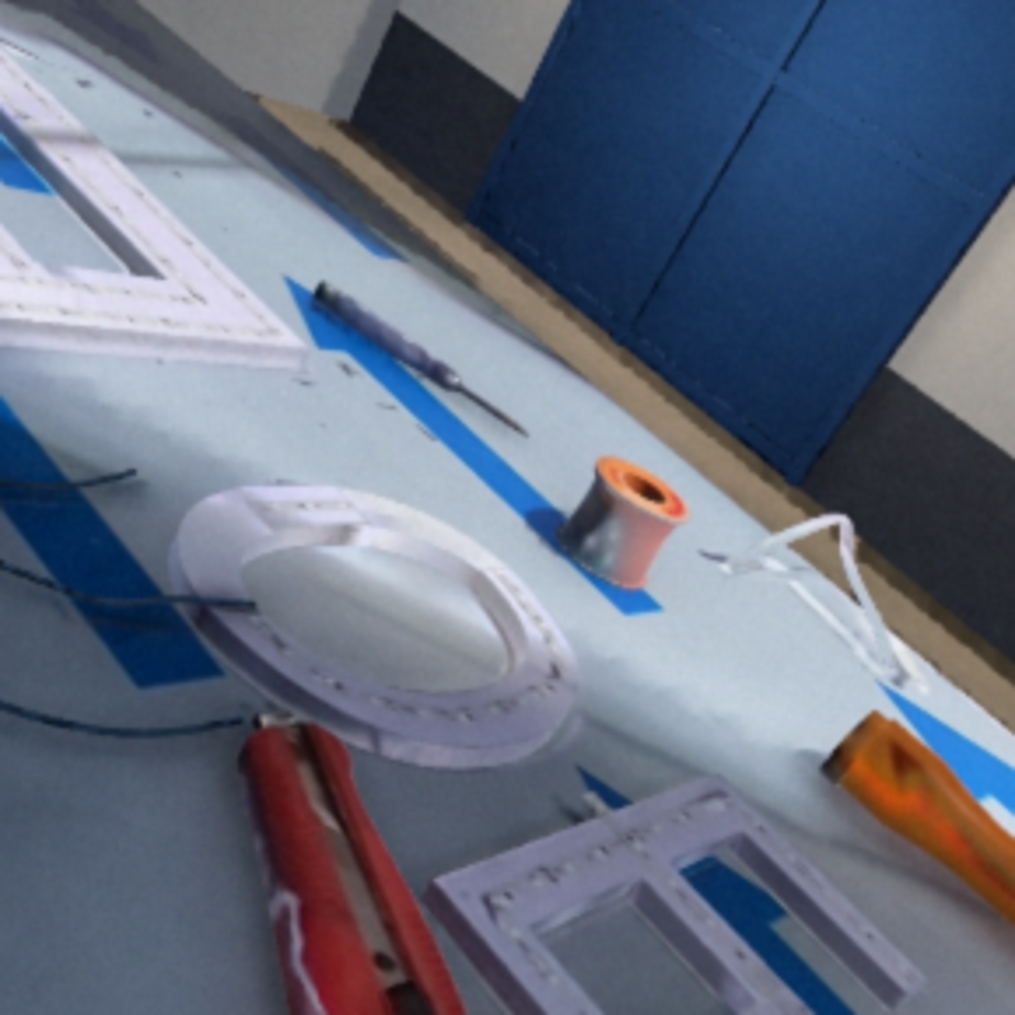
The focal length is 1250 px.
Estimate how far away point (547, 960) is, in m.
0.321
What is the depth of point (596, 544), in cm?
53.7
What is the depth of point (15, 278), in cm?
47.6
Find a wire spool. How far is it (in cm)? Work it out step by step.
Location: (596, 526)
Edge pixels: (585, 499), (659, 549)
Apparent size = √((659 − 585)² + (549 − 499)²) = 89 px
True size ≈ 3.8 cm
Distance = focal length × true size / apparent size = 1250 × 3.8 / 89 = 53.4 cm
